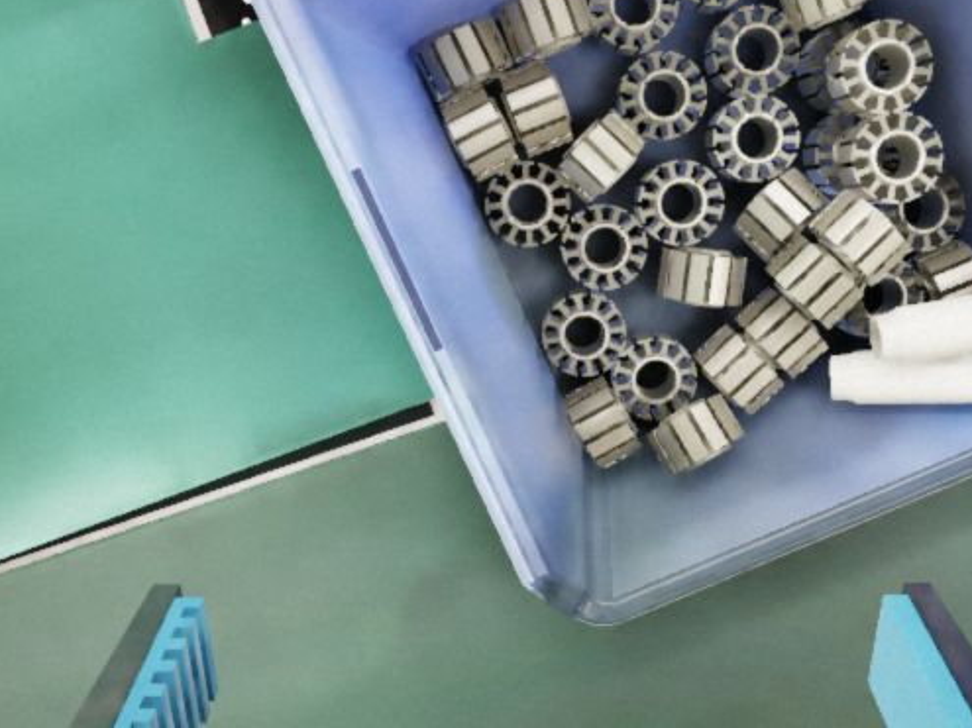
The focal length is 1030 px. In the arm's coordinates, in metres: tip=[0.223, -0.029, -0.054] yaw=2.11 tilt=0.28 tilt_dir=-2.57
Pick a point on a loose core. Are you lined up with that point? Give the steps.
Loose core: pixel (849, 222)
Going straight down, the gripper lands at: (539, 555)
Error right in the image ≈ 0.058 m
Error up in the image ≈ 0.055 m
Image right, in the arm's axes = (cos(yaw), sin(yaw)) = (cos(2.11), sin(2.11)) = (-0.513, 0.858)
Image up, in the arm's axes = (-sin(yaw), cos(yaw)) = (-0.858, -0.513)
Move = error right × image right + error up × image up = 0.058 × (-0.513, 0.858) + 0.055 × (-0.858, -0.513) = (-0.077, 0.022) m
New position = tip + move = (0.223, -0.029) + (-0.077, 0.022) = (0.146, -0.007) m
Distance to move = √((-0.077)² + 0.022²) = 0.080 m
Lined up (within 0.02 m)? 0.080 ≥ 0.02, so no
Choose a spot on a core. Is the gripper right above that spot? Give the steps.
Core: pixel (594, 157)
Going straight down, the gripper lands at: (539, 555)
Error right in the image ≈ 0.011 m
Error up in the image ≈ 0.067 m
Image right, in the arm's axes = (cos(yaw), sin(yaw)) = (cos(2.11), sin(2.11)) = (-0.513, 0.858)
Image up, in the arm's axes = (-sin(yaw), cos(yaw)) = (-0.858, -0.513)
Move = error right × image right + error up × image up = 0.011 × (-0.513, 0.858) + 0.067 × (-0.858, -0.513) = (-0.063, -0.025) m
New position = tip + move = (0.223, -0.029) + (-0.063, -0.025) = (0.160, -0.054) m
Distance to move = √((-0.063)² + (-0.025)²) = 0.068 m
Lined up (within 0.02 m)? 0.068 ≥ 0.02, so no
